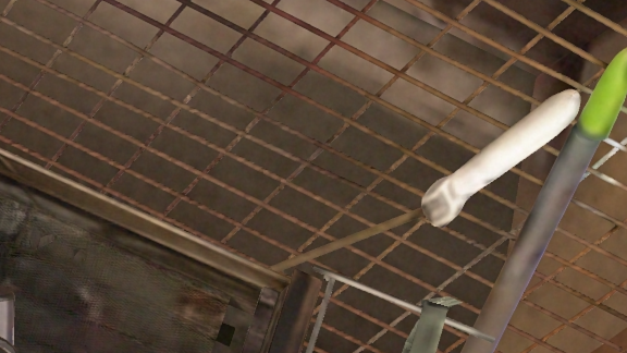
Q1. Straight-line distance, the point at (454, 191) to the white rod located at (564, 102) in m?
A1. About 0.10m.

Q2. What's the spatial distance between the point at (455, 315) and the point at (161, 7) in m?
A2. About 0.43m.

Q3. Quick one: the point at (361, 157) nearer the lens than the white rod located at (564, 102)?
A3. Nope.

Q4. Which object, the point at (433, 234) or the point at (44, 247), has more distance to the camera?
A4. The point at (433, 234).

Q5. Which is nearer to the camera, would you say: the point at (8, 104) or the point at (454, 191)?
A5. The point at (454, 191).

